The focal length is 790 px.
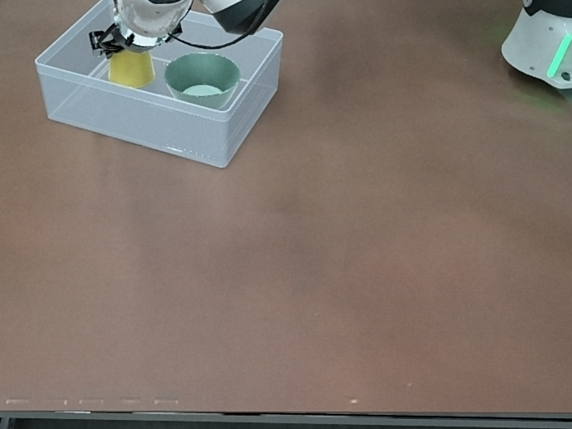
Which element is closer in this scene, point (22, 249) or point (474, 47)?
point (22, 249)

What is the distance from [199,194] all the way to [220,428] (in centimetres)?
76.6

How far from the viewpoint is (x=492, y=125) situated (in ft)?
4.16

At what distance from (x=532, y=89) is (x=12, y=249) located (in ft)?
2.86

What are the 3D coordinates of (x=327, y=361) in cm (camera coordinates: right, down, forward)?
(4.8, 17.0, 92.4)

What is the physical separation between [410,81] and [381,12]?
0.23 meters

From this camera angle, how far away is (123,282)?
3.247 ft

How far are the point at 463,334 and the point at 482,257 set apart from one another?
0.444 ft

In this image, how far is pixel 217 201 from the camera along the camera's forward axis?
3.631ft

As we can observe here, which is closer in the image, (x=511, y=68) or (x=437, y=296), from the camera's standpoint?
(x=437, y=296)

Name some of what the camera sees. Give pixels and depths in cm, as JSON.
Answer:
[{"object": "light green bowl", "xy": [220, 78], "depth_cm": 128.5}]

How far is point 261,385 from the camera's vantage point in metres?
0.90

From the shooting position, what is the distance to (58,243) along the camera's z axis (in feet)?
3.38

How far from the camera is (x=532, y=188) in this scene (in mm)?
1166

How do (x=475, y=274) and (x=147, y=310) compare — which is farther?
(x=475, y=274)

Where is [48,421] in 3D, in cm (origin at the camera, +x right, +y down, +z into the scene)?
(-51.2, 44.5, 168.8)

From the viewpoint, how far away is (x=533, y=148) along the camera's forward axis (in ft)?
4.04

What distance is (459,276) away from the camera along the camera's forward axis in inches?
40.67
